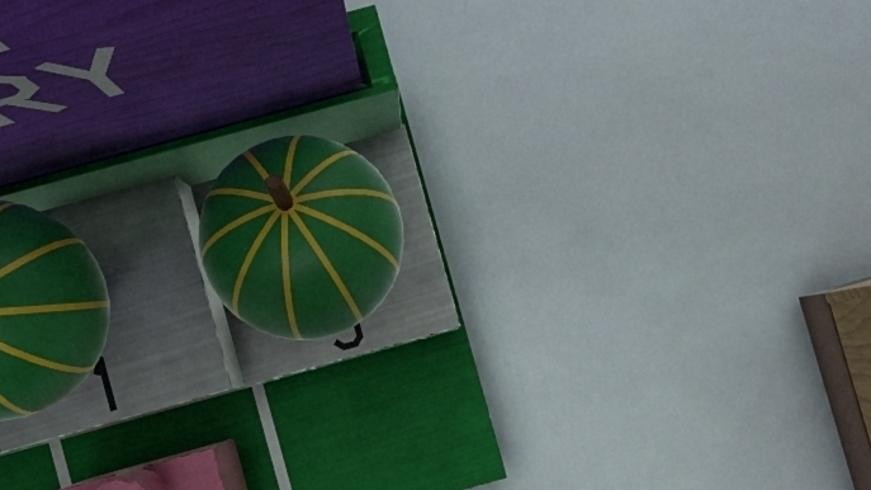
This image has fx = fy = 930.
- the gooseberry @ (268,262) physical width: 0.04 m.
